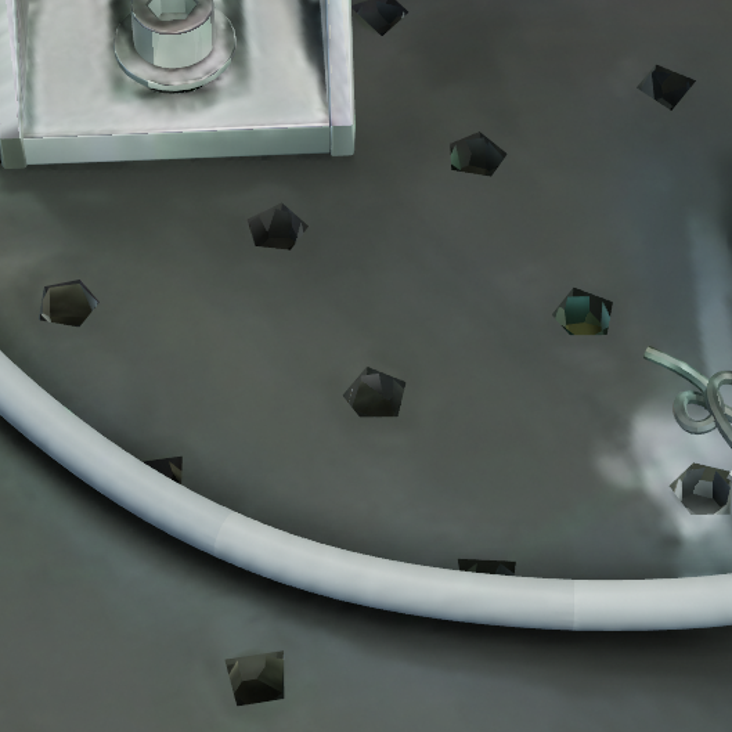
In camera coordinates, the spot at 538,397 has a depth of 24.8cm.
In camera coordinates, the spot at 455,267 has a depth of 25.9cm.
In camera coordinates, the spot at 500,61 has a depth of 27.7cm.
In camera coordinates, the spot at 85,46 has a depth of 27.1cm.
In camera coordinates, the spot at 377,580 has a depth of 22.7cm.
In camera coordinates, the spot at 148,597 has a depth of 23.3cm.
